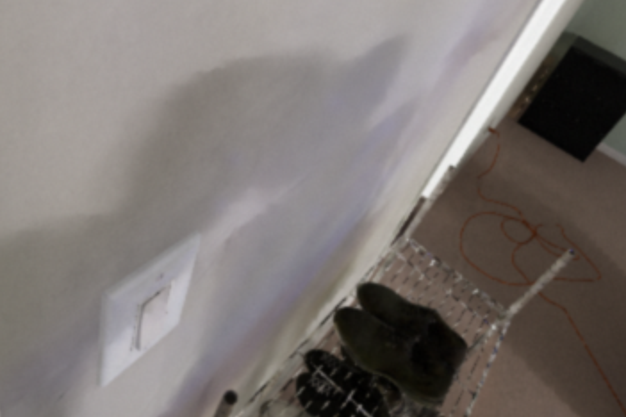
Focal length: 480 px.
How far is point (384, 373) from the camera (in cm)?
112.7
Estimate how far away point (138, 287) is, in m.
0.313
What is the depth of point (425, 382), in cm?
108.5
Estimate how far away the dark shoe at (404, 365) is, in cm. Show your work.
Physical size ~ 28.1 cm
Opposite edges: (337, 334), (451, 386)
Apparent size = sqrt((451 - 337)**2 + (386 - 334)**2) = 125 px
Depth = focal length * physical size / apparent size = 480 * 28.1 / 125 = 107.9 cm
